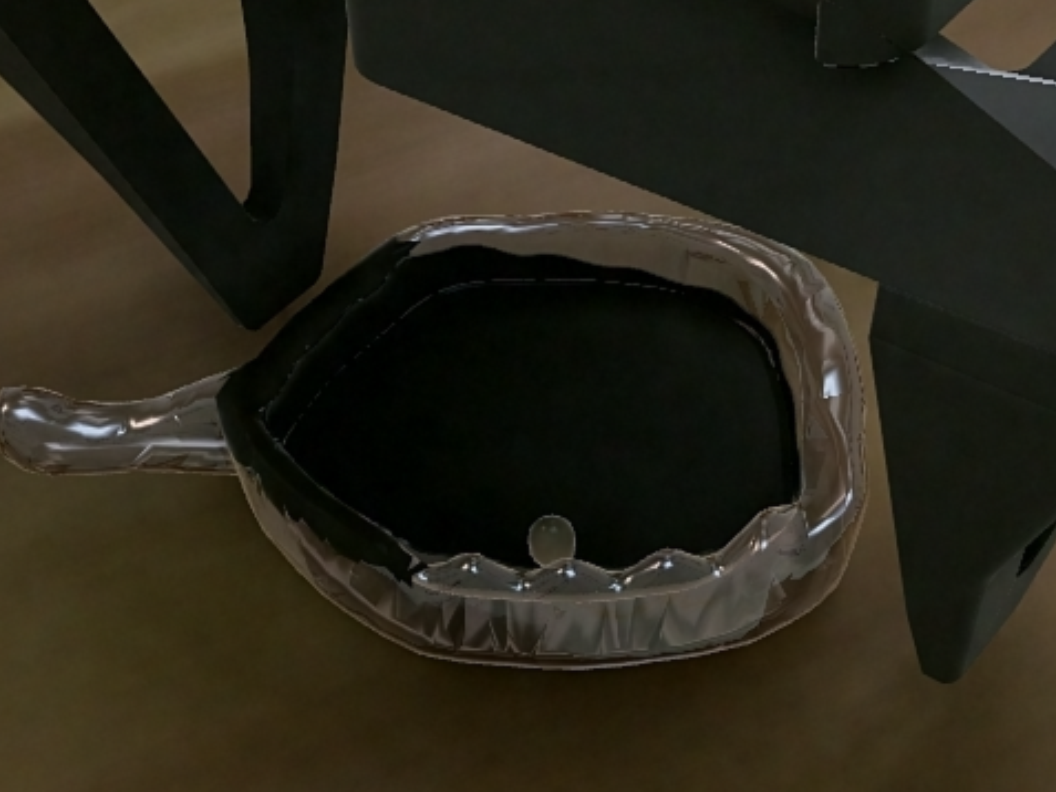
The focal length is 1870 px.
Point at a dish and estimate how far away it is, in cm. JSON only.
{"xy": [596, 357], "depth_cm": 24.2}
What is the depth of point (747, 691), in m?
0.22
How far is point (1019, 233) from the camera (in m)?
0.12
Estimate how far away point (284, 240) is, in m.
0.24
